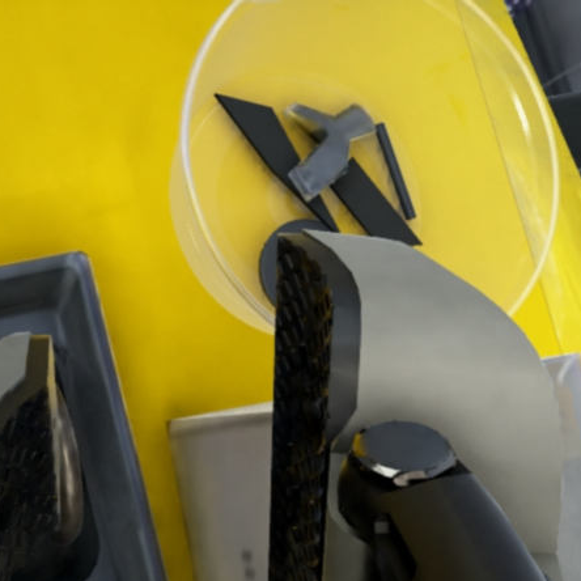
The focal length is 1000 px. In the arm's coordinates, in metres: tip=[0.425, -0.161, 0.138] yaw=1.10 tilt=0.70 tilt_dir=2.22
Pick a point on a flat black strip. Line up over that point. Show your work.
Flat black strip: at (284, 158)
Spot straight below the gripper: (1, 407)
Offset right in the image ~ 0.107 m
Offset up in the image ~ 0.095 m
Image right, in the arm's axes = (cos(yaw), sin(yaw)) = (cos(1.10), sin(1.10)) = (0.454, 0.891)
Image up, in the arm's axes = (-sin(yaw), cos(yaw)) = (-0.891, 0.454)
Move = offset right * image right + offset up * image up = 0.107 * (0.454, 0.891) + 0.095 * (-0.891, 0.454) = (-0.036, 0.138) m
Goal = tip + move = (0.425, -0.161) + (-0.036, 0.138) = (0.389, -0.023) m
Distance to move = sqrt((-0.036)**2 + 0.138**2) = 0.143 m
Lined up before the move (within 0.02 m)? 0.143 >= 0.02, so no
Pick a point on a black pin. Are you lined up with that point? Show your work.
Black pin: at (393, 158)
Spot straight below the gripper: (1, 407)
Offset right in the image ~ 0.153 m
Offset up in the image ~ 0.099 m
Image right, in the arm's axes = (cos(yaw), sin(yaw)) = (cos(1.10), sin(1.10)) = (0.454, 0.891)
Image up, in the arm's axes = (-sin(yaw), cos(yaw)) = (-0.891, 0.454)
Move = offset right * image right + offset up * image up = 0.153 * (0.454, 0.891) + 0.099 * (-0.891, 0.454) = (-0.019, 0.181) m
Goal = tip + move = (0.425, -0.161) + (-0.019, 0.181) = (0.406, 0.020) m
Distance to move = sqrt((-0.019)**2 + 0.181**2) = 0.182 m
Lined up (within 0.02 m)? 0.182 >= 0.02, so no
